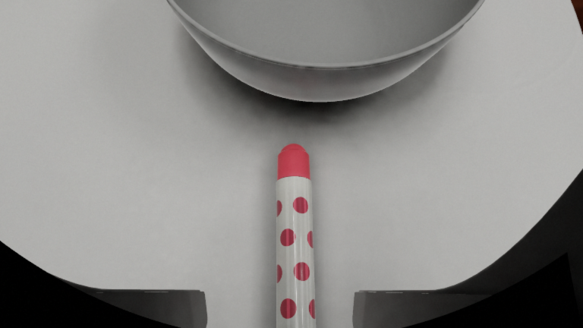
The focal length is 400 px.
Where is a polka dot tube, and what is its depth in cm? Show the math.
Pixel: (302, 300)
Endpoints: (276, 252), (313, 252)
Size in pixels = 313 − 276 = 37 px
Actual size ≈ 1.7 cm
Distance = focal length × actual size ÷ size in pixels = 400 × 1.7 ÷ 37 = 18.4 cm
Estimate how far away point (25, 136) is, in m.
0.22
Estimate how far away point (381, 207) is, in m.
0.21
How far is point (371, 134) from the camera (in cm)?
22.7
